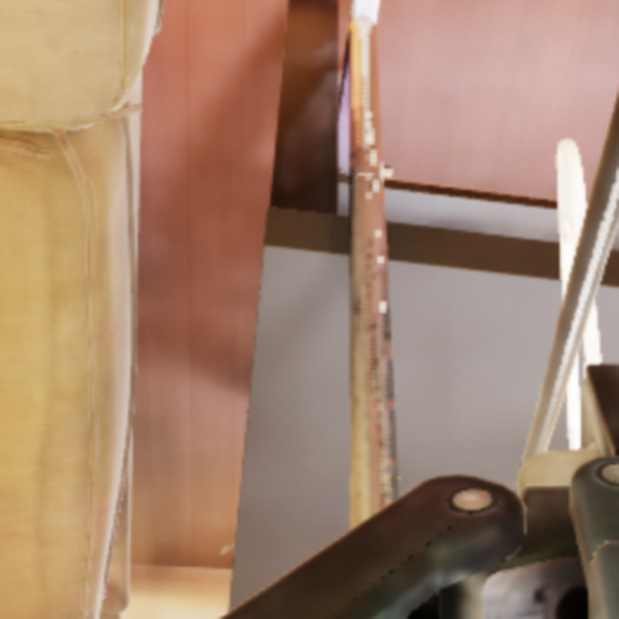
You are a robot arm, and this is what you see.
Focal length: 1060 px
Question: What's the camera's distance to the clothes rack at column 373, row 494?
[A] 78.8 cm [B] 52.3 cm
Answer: [B]

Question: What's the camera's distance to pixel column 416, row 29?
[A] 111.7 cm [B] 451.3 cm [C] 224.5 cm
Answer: [A]

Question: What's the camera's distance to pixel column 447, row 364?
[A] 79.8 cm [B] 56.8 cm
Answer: [A]

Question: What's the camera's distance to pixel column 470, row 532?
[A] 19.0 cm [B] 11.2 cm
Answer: [B]

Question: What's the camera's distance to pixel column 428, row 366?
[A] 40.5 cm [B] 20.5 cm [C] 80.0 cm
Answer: [C]

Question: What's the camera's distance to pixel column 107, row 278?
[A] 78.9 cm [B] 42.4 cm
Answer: [A]

